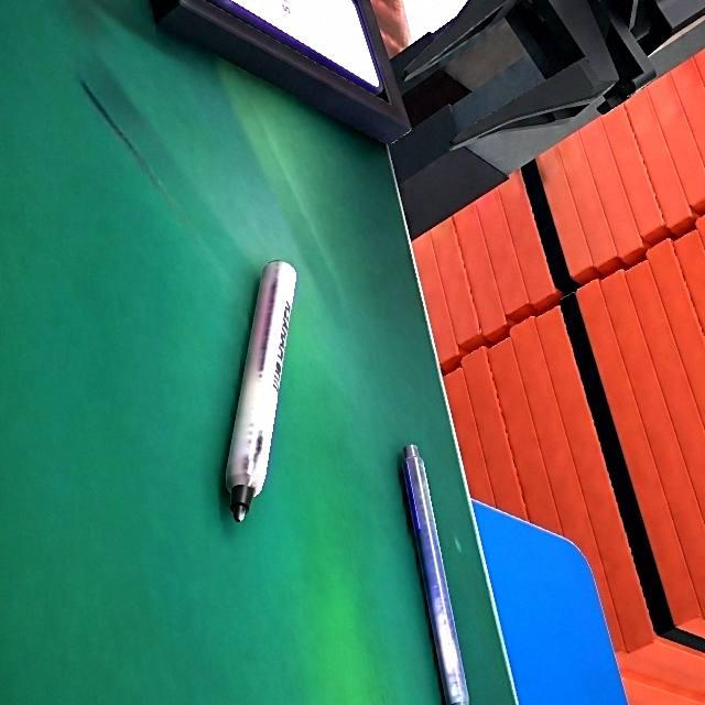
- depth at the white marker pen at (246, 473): 24.4 inches
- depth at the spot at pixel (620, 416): 80.5 inches
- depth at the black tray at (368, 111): 34.4 inches
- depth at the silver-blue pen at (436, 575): 27.8 inches
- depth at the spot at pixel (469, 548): 29.9 inches
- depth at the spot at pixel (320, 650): 24.7 inches
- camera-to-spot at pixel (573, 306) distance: 84.9 inches
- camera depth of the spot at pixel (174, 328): 25.8 inches
